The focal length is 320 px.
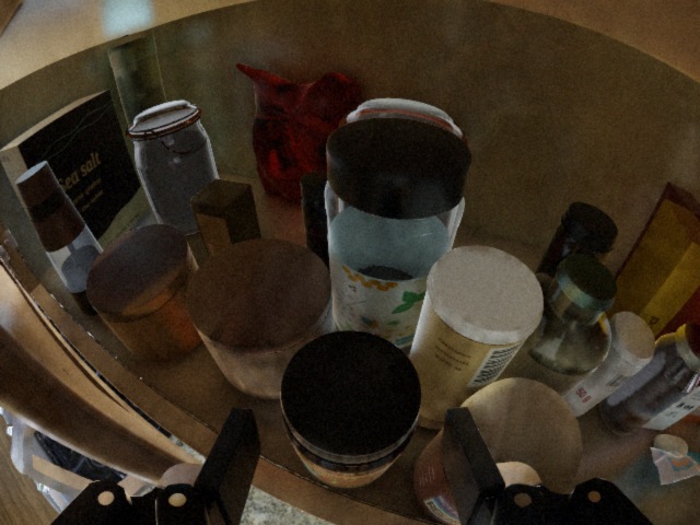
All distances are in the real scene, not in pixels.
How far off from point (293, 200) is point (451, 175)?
0.875 ft

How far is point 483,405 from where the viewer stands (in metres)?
0.112

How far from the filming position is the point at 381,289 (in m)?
0.153

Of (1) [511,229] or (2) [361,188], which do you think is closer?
(2) [361,188]

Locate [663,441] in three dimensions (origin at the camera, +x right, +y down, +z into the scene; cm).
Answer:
(24.6, 14.0, 13.7)

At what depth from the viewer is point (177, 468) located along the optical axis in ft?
0.217

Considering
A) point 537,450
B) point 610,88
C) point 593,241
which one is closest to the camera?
point 537,450

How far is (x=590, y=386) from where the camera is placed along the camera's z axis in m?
0.152

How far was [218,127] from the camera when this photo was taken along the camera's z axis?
0.373 metres

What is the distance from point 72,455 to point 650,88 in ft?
4.107

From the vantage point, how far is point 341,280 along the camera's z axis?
167 mm

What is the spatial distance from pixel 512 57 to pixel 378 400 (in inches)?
10.59

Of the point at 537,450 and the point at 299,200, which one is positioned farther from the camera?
the point at 299,200

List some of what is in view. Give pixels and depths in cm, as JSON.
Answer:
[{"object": "pepper mill", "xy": [50, 205], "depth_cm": 17.2}, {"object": "round lidded container", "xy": [153, 263], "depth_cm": 19.8}]

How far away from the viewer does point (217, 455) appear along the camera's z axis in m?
0.071

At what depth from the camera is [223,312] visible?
0.542 feet

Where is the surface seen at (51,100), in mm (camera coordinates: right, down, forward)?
(-348, -189, 225)

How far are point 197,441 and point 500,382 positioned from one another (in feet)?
0.586
